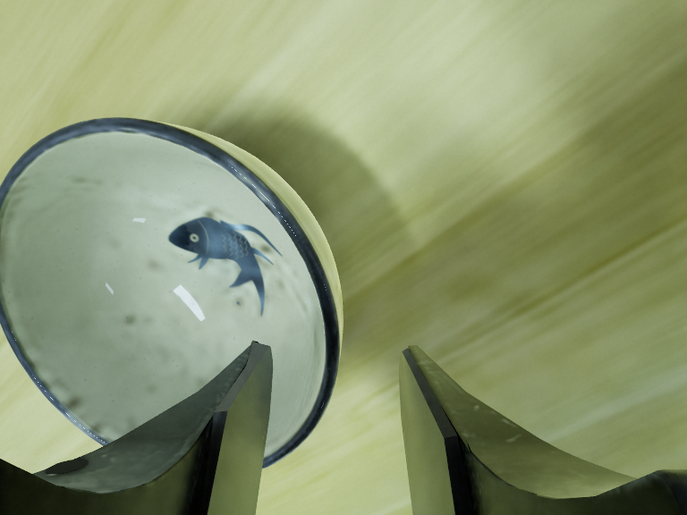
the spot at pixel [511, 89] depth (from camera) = 16 cm.
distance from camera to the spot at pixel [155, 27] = 19 cm.
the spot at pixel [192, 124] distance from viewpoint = 20 cm.
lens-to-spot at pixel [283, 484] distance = 25 cm.
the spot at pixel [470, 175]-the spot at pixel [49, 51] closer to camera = The spot at pixel [470, 175].
